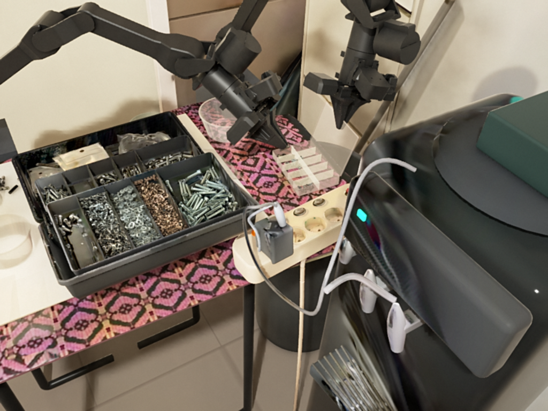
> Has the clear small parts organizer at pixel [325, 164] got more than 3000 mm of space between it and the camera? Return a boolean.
False
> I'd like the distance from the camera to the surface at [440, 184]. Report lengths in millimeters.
627
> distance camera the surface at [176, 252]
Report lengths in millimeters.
786
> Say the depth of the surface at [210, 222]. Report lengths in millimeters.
794
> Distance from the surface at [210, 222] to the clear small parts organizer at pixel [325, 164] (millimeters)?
355
